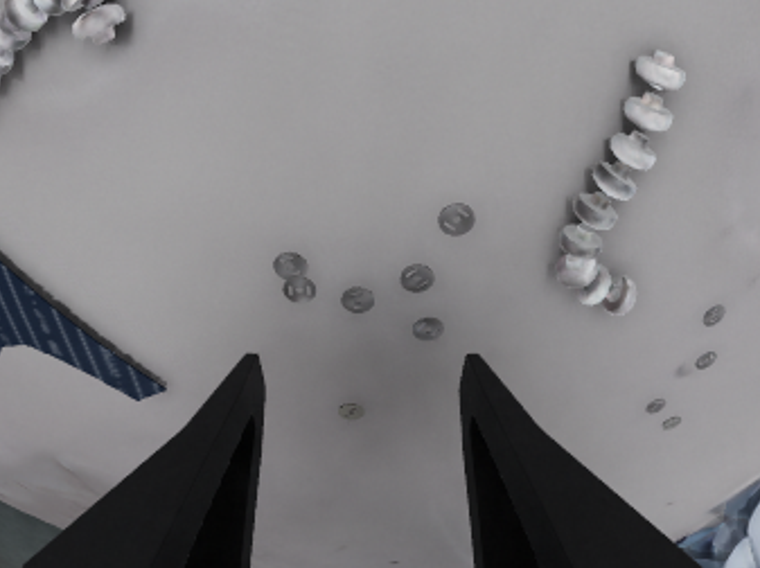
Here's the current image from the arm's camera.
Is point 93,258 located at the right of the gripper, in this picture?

No

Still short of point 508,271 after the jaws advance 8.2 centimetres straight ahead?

No

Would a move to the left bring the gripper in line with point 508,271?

No

